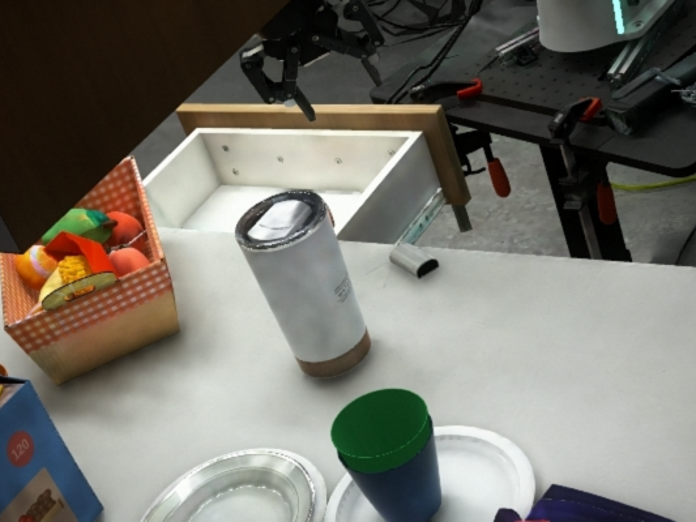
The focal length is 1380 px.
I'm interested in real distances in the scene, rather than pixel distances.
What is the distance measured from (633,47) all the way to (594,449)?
2.924 feet

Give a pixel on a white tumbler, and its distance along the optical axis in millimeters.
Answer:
(321, 281), 1260 millimeters

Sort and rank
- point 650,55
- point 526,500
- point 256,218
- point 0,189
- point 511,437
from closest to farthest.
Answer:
point 0,189, point 526,500, point 511,437, point 256,218, point 650,55

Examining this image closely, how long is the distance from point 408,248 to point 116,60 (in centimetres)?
78.3

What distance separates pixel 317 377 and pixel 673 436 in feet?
1.18

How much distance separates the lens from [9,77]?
0.62m

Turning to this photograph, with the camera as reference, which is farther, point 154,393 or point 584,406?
point 154,393

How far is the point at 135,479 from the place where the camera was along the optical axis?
1.29 meters

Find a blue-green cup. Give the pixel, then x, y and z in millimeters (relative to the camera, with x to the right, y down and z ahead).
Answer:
(398, 428), at (42, 138, 1137)

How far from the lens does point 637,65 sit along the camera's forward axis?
1.85 meters

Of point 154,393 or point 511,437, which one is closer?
point 511,437

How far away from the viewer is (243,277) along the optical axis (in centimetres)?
152.3

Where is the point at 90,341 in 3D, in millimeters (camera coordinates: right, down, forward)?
(-268, 84, 1441)

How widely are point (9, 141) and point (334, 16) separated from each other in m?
0.79

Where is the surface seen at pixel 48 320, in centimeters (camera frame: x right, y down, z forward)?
(-30.4, 6.0, 140.7)

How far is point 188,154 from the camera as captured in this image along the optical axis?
2.00 metres

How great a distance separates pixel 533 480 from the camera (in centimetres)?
110.3

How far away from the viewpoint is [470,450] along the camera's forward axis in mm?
1169

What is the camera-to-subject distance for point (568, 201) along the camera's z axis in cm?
181.1
